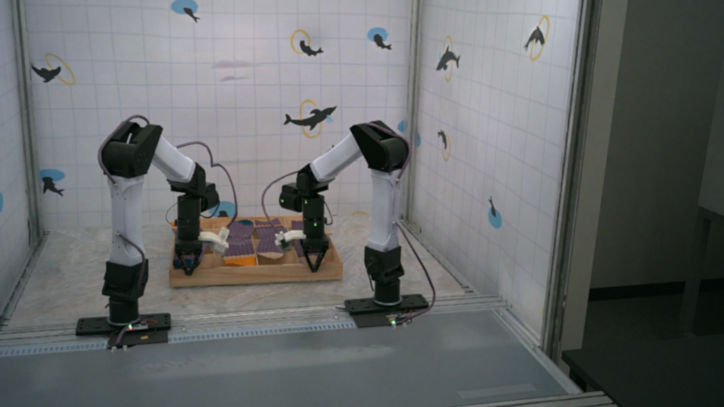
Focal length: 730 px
distance from camera to the point at [198, 232] (centimetres): 181
distance from camera to the point at [387, 49] (centimetres): 241
distance from camera to the point at [317, 64] (centimetres): 237
distance from camera to the point at [599, 382] (centimetres): 147
distance from camera to the point at [15, 287] (centimetres): 193
distance from camera to the point at [465, 222] (centimetres): 210
